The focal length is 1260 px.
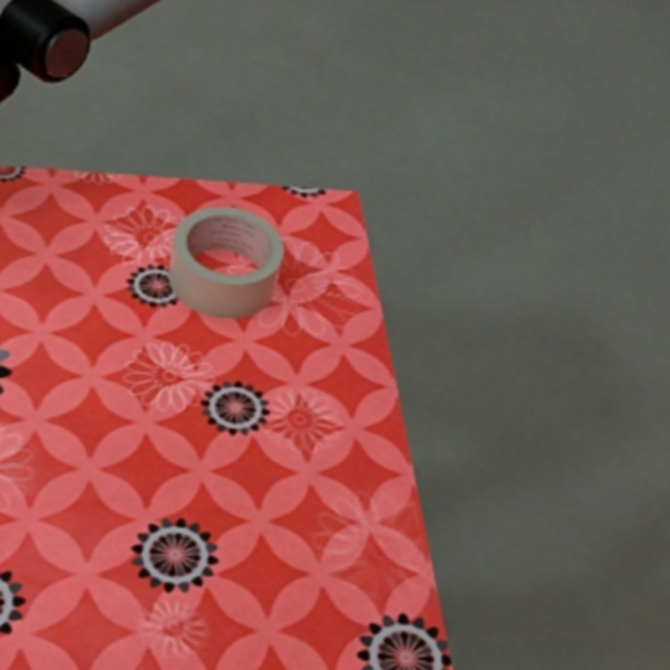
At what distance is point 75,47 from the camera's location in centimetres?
109.5

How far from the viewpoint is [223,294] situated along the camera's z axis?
1.133 metres

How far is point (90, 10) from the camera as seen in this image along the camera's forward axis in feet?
3.608

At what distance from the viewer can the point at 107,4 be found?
1107mm

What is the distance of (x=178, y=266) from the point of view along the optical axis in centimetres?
114.0

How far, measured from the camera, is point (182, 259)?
1.133 meters

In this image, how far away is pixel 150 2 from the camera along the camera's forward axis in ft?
3.749

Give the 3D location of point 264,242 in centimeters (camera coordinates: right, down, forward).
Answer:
(-6.6, -8.7, 118.1)

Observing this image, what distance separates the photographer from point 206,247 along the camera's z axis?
1.207 metres

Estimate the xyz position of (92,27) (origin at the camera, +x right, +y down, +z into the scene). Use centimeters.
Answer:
(-21.2, -27.0, 110.8)
